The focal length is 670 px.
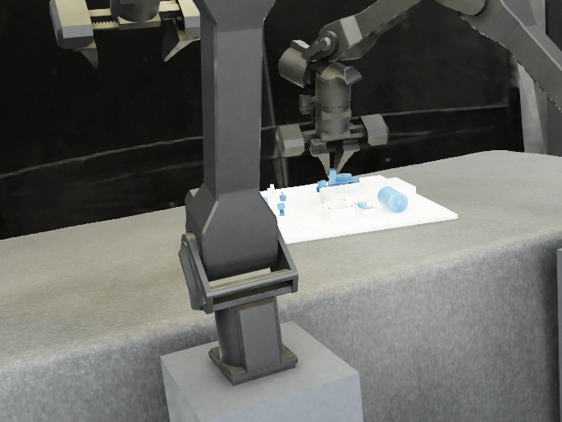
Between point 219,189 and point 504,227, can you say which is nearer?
point 219,189

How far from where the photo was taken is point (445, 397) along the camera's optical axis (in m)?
0.844

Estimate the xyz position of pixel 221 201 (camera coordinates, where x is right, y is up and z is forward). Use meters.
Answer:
(-0.049, 0.008, 0.548)

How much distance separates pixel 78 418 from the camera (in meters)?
0.679

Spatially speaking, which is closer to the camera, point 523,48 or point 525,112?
point 523,48

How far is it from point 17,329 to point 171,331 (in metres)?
0.185

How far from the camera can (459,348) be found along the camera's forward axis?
842mm

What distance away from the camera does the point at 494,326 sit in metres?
0.858

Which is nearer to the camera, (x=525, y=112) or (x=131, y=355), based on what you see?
(x=131, y=355)

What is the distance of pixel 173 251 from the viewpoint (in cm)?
99.6

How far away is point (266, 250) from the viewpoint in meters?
0.582

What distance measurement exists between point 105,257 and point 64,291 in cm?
14.7

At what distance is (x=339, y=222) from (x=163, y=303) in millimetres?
349

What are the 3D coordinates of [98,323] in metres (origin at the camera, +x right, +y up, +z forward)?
(-0.201, -0.125, 0.737)

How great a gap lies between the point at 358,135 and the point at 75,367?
637mm

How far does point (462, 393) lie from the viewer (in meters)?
0.852

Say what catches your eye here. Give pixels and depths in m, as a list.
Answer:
- large blue cylinder (387, 194): 1.058 m

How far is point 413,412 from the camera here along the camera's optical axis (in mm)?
829
